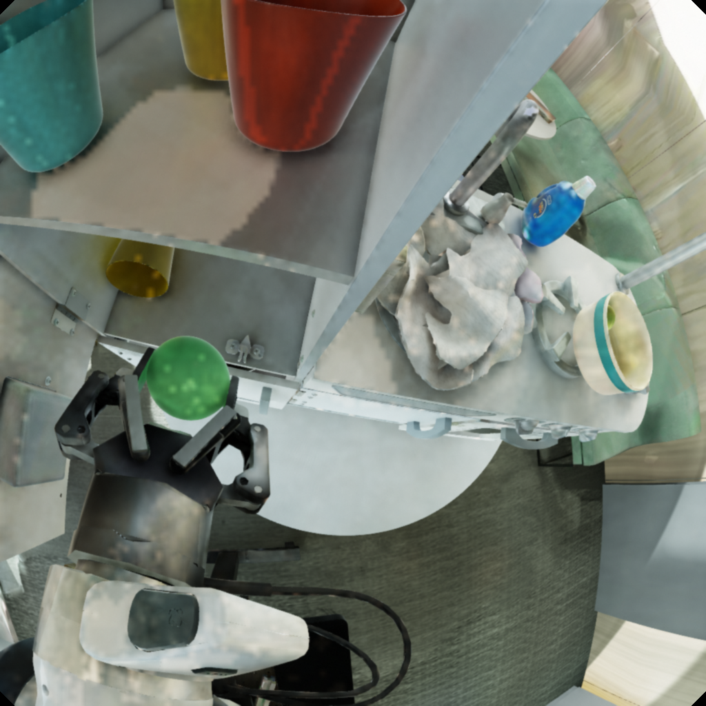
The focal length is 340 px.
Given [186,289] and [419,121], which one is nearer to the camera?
[419,121]

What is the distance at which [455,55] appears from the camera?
66 millimetres

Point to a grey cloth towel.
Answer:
[479,278]

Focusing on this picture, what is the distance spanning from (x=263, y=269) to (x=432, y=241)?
0.656ft

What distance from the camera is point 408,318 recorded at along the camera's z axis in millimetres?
304

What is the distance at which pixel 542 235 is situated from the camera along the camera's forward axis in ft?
1.237

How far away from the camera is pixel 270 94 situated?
0.105 meters

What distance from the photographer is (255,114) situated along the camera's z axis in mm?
119

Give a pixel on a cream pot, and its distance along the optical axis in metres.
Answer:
[631, 358], 0.349 metres

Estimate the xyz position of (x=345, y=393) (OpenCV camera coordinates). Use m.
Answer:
(-0.008, 0.043, 0.355)

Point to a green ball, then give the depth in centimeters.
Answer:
(200, 376), 22.0 centimeters

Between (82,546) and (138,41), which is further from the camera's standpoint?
(138,41)

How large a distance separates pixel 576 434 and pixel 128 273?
70.0cm

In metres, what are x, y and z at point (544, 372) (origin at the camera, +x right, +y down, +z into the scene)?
(0.230, 0.024, 0.359)

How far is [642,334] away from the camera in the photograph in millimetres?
332

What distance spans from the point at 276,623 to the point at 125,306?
371 millimetres

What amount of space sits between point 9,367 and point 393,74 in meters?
0.367

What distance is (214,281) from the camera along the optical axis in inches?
14.46

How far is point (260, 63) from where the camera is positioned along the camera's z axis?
3.54 inches

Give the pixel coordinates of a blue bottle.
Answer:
(547, 215)

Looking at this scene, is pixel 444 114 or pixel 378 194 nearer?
pixel 444 114
